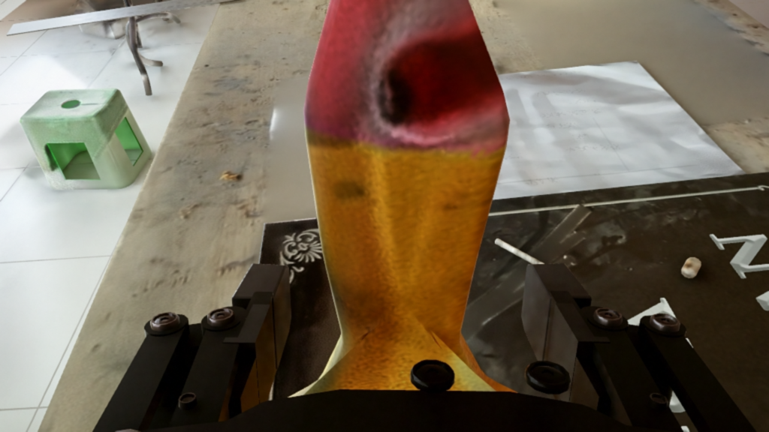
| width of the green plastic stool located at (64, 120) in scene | 29.8 centimetres |
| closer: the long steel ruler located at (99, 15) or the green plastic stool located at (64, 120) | The long steel ruler |
